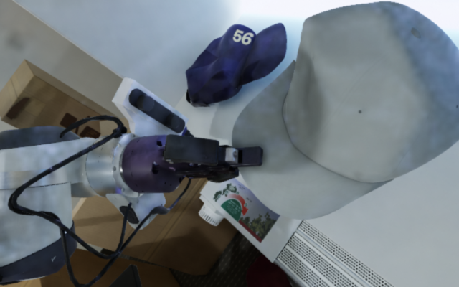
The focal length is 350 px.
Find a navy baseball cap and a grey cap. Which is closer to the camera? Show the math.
Navy baseball cap: at (223, 62), depth ~ 74.2 cm
Grey cap: at (325, 131), depth ~ 33.3 cm
Comparison: 33.3 < 74.2
Closer: grey cap
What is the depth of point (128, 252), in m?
1.28
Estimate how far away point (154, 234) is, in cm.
131.3
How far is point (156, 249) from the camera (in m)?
1.35
